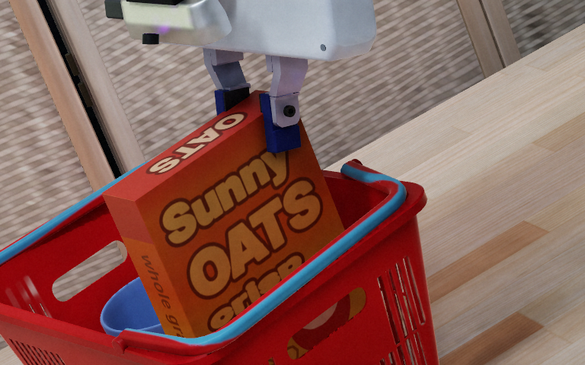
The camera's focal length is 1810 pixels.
**Which is farther away in this picture, the spot at pixel (407, 112) or the spot at pixel (532, 210)?**
The spot at pixel (407, 112).

**What's the distance from my viewpoint to the spot at pixel (560, 266)?**
4.2 ft.

**Between the spot at pixel (297, 36) and the spot at pixel (464, 320), which is further from where the shot was taken?**
The spot at pixel (464, 320).

